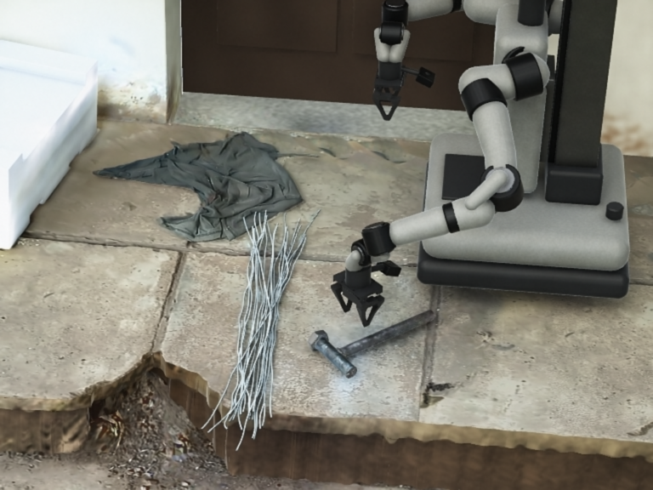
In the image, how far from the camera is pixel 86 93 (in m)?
4.962

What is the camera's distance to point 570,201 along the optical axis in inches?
176.57

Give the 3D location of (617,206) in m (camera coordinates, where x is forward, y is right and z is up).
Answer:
(4.432, 0.671, 0.089)

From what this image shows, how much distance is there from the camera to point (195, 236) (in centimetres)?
469.8

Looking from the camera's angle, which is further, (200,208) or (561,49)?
(200,208)

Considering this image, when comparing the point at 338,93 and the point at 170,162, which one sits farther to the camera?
the point at 338,93

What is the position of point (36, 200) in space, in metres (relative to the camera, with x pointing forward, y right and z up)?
(4.752, -0.717, 0.110)

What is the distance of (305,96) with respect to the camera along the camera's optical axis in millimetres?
5344

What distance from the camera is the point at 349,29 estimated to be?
205.30 inches

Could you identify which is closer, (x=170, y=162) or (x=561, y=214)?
(x=561, y=214)

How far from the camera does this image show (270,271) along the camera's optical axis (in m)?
4.576

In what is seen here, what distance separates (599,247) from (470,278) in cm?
30.2

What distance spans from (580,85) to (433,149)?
0.495 meters

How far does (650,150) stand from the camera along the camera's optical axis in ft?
16.595

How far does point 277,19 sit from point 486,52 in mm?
573

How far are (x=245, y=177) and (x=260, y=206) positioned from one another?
144mm

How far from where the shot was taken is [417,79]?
15.231 ft
